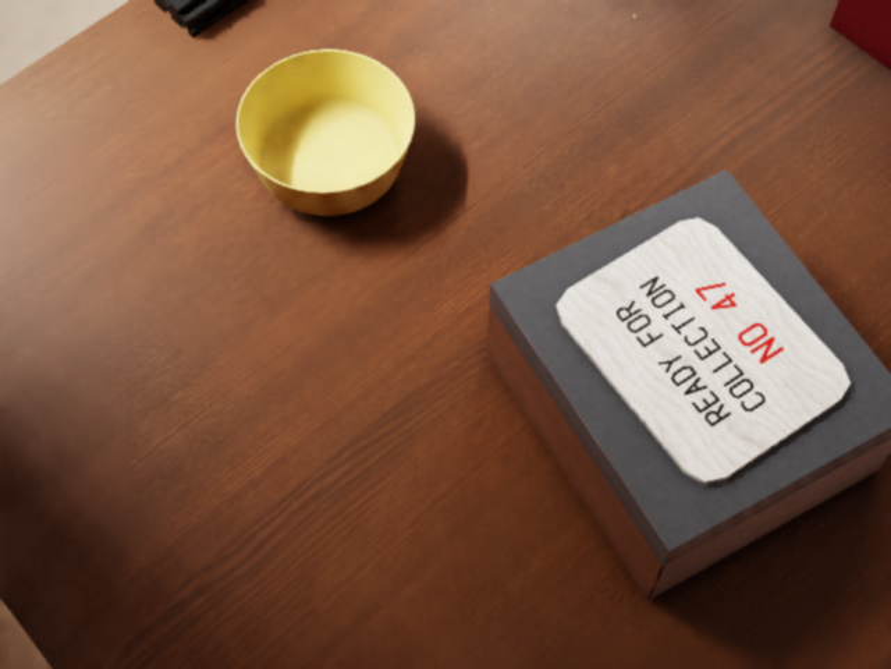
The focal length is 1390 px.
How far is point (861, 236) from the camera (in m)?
0.94
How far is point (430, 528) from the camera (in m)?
0.84
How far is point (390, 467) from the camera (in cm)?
85.8
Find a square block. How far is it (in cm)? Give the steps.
Pixel: (847, 442)
Edge pixels: (601, 230), (790, 519)
Size in pixels = sqrt((790 - 601)^2 + (519 - 230)^2) = 345 px
Physical size ≈ 20.3 cm
Distance = focal length * physical size / size in pixels = 1390 * 20.3 / 345 = 81.8 cm
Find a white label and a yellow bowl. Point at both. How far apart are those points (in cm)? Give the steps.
White label: at (677, 300), depth ≈ 81.3 cm
Yellow bowl: at (300, 134), depth ≈ 97.5 cm
Offset in the image plane ≈ 26.6 cm
Depth offset = 97.5 - 81.3 = 16.2 cm
Straight-line distance = sqrt(offset in the image plane^2 + depth offset^2) = sqrt(26.6^2 + 16.2^2) = 31.1 cm
